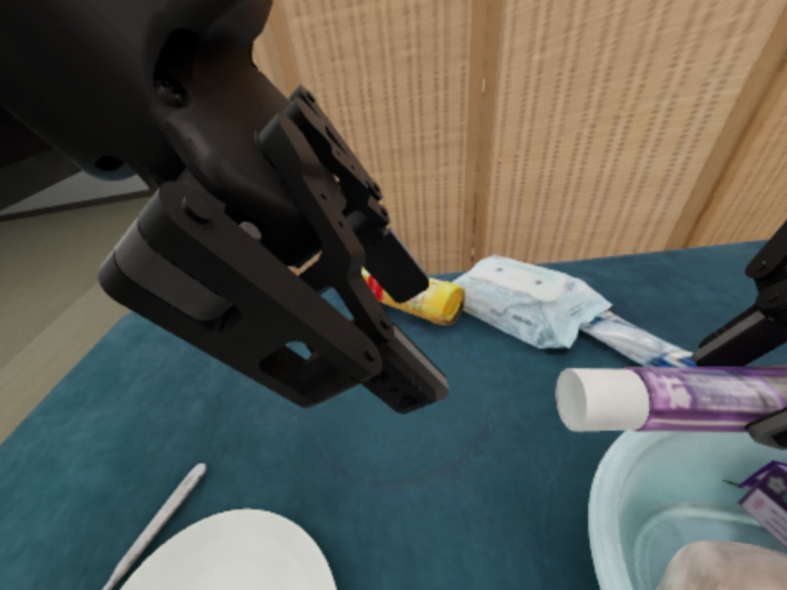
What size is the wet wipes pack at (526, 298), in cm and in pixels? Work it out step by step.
Actual size ≈ 15.8 cm
Opposite edges: (467, 272), (581, 323)
Size in pixels = √((581 - 467)² + (323 - 272)²) = 125 px
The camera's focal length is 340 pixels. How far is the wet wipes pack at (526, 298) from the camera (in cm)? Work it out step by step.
Distance from the camera = focal length × actual size / size in pixels = 340 × 15.8 / 125 = 43.0 cm
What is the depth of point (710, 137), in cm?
67.3
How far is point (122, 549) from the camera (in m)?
0.335
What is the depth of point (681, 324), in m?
0.422
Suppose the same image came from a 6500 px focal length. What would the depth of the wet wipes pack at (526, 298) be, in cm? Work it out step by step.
Distance from the camera = focal length × actual size / size in pixels = 6500 × 15.8 / 125 = 821.6 cm
